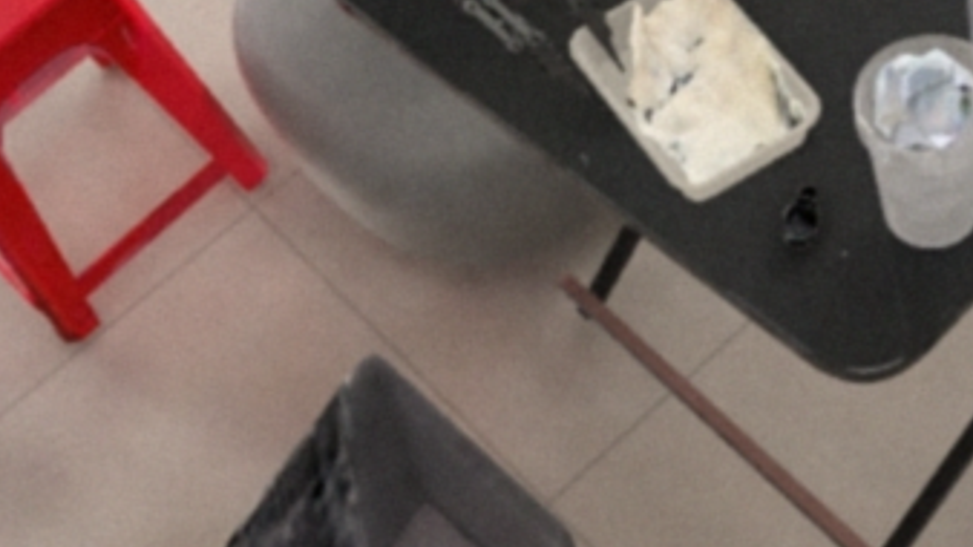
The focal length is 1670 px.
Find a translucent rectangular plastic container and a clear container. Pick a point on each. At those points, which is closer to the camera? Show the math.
Translucent rectangular plastic container: pixel (698, 93), depth: about 121.4 cm
Clear container: pixel (957, 179), depth: about 103.5 cm
Depths: 103.5 < 121.4
Closer to the camera: clear container
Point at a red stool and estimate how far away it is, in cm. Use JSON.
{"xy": [15, 15], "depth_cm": 184.7}
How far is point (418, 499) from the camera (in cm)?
185.7
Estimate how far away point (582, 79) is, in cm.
126.1
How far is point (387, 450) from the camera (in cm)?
180.3
